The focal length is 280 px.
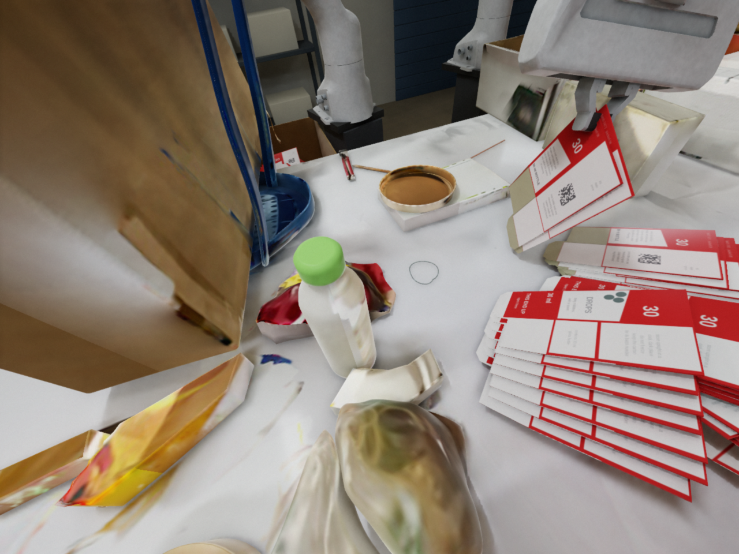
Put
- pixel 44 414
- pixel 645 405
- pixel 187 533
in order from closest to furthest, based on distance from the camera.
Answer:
pixel 645 405 → pixel 187 533 → pixel 44 414

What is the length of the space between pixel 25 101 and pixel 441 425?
1.360ft

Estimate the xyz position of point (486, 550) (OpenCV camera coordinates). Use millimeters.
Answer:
(101, 236, 237)

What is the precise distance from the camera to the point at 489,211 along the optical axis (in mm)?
524

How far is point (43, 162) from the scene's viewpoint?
0.179 metres

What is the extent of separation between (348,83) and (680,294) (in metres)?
0.825

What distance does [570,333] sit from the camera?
0.970 feet

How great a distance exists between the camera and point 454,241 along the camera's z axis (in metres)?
0.482

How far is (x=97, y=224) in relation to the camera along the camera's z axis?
0.204m

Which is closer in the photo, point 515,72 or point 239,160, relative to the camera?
point 239,160

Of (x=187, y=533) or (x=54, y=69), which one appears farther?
(x=187, y=533)

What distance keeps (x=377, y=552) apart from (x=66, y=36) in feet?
1.531

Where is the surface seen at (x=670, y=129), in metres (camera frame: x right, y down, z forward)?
(0.452, -0.222, 0.414)

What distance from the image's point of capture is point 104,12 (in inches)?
10.79

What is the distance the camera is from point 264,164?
0.600 m

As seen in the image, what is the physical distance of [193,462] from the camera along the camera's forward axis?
0.303 meters

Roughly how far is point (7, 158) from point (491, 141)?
800 mm
